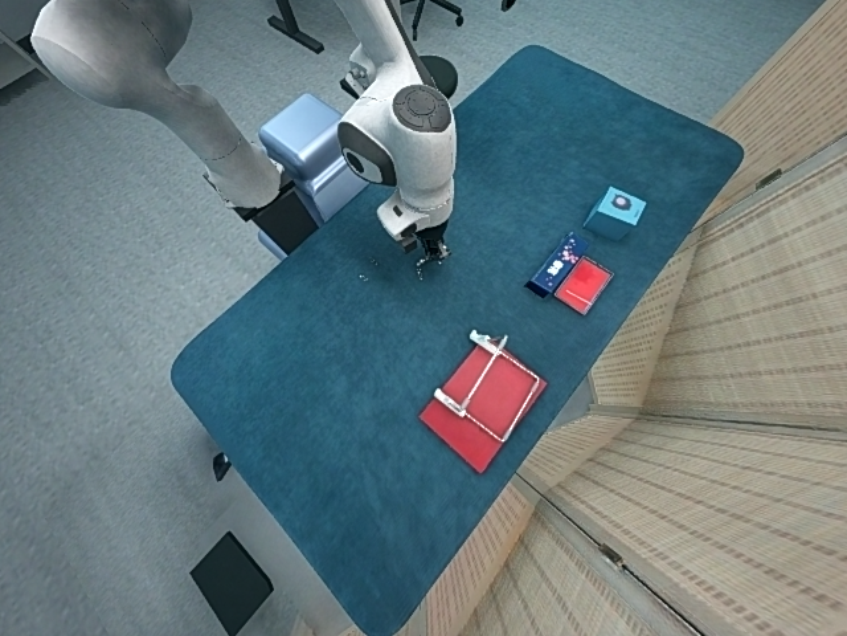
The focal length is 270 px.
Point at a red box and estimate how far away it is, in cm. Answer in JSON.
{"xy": [581, 297], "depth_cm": 61.1}
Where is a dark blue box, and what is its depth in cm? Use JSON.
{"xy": [560, 256], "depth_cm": 61.8}
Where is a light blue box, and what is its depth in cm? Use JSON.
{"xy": [620, 212], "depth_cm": 60.6}
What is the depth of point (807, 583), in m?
0.281
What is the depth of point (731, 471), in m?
0.496
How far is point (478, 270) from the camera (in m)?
0.657
